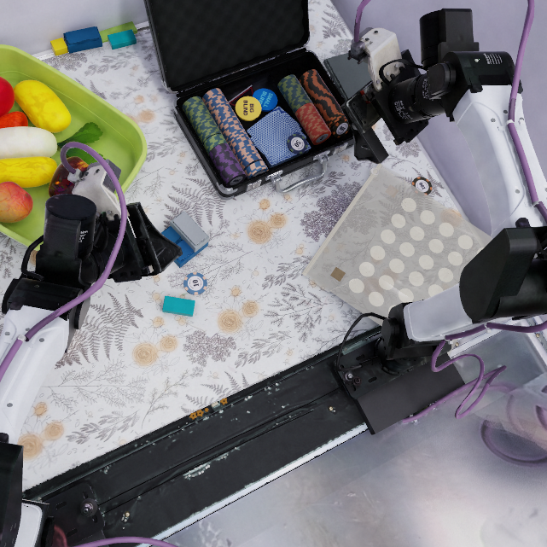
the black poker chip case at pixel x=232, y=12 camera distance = 112.8 centimetres.
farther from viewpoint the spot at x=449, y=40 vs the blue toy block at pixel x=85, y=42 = The blue toy block at pixel x=85, y=42.
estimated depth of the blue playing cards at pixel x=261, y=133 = 116.8 centimetres.
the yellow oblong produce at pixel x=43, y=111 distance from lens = 107.1 centimetres.
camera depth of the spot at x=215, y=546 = 93.7 centimetres.
